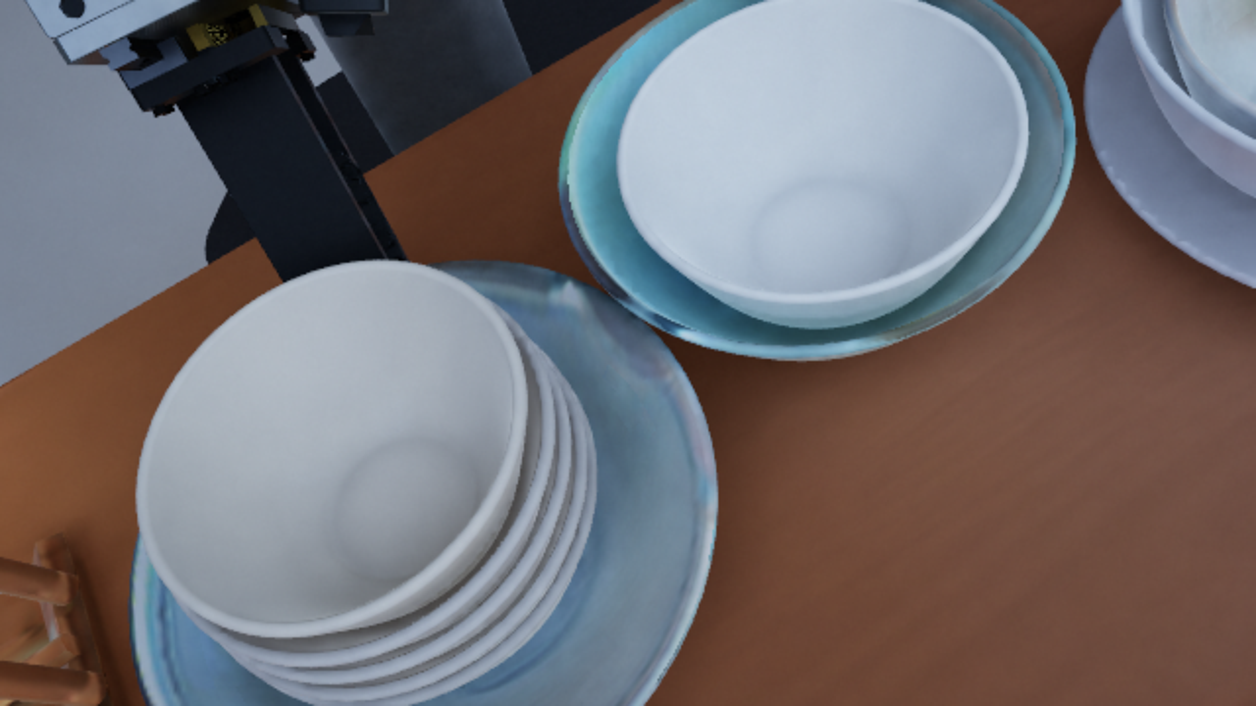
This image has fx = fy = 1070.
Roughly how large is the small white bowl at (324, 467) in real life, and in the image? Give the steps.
Actual size ~ 9.7 cm
Edge pixels: (137, 481), (525, 416)
Size in pixels = sqrt((525 - 137)**2 + (481 - 416)**2) = 393 px
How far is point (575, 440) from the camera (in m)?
0.27
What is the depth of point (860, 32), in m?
0.34
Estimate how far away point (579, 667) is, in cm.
29.1
